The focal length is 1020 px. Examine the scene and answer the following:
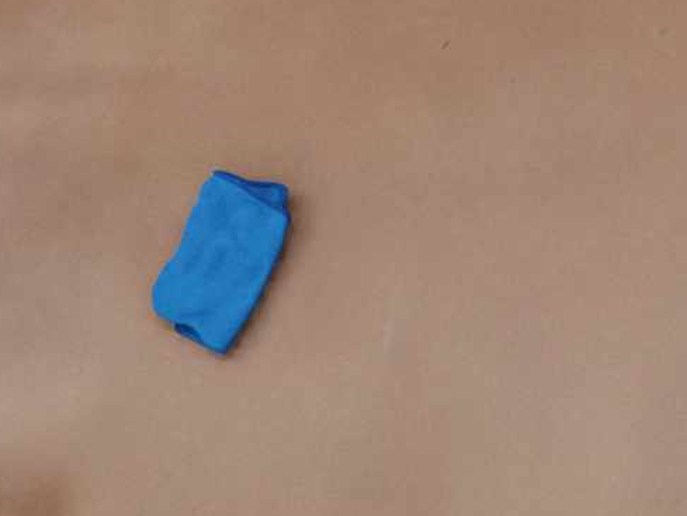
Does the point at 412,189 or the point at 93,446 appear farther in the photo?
the point at 93,446

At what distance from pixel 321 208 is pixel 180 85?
268 millimetres

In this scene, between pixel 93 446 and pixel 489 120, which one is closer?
pixel 489 120

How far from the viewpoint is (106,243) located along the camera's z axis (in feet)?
3.53

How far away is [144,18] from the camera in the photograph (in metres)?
1.19

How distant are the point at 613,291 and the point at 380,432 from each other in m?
0.21

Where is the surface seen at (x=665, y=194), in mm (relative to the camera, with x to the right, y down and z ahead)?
(245, -49, 795)

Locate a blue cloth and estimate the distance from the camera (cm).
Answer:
(224, 220), 97.0 cm

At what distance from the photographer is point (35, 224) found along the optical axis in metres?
1.14

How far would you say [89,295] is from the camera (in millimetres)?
1058

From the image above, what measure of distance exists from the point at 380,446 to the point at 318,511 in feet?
0.24

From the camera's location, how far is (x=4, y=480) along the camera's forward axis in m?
1.01

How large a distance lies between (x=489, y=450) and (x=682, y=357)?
0.511 ft

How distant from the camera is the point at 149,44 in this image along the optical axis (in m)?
1.17

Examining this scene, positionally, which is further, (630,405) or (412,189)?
(412,189)

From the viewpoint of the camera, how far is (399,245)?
895mm

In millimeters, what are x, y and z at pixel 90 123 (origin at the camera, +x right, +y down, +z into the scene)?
(-292, -156, 1165)

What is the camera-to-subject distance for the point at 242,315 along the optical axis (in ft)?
3.04
